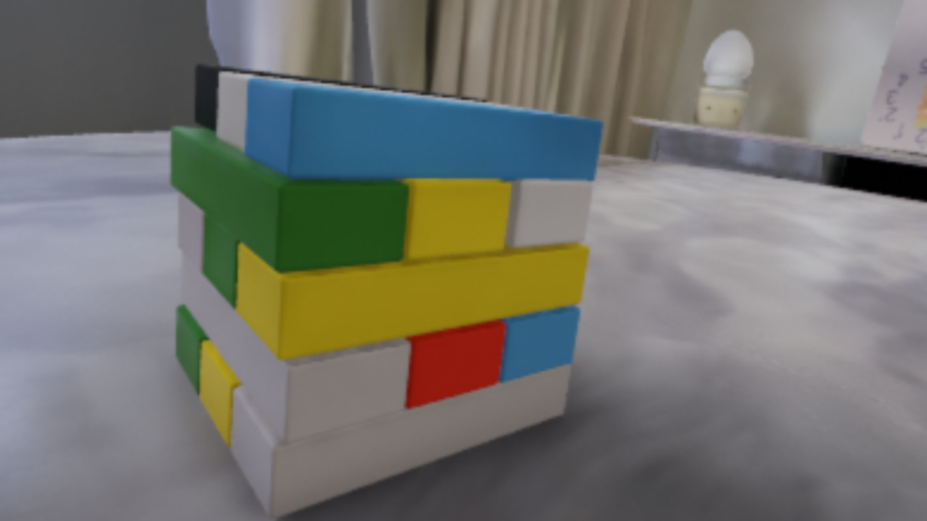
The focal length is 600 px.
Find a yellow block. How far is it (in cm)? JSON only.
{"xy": [474, 224], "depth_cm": 8.1}
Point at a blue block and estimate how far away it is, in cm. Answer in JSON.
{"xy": [391, 127], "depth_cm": 7.3}
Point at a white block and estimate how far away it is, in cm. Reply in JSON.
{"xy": [260, 462], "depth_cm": 7.4}
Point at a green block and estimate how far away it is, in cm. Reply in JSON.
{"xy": [265, 222], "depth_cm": 6.8}
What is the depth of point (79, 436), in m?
0.083
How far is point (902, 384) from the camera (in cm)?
14.0
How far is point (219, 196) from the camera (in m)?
0.081
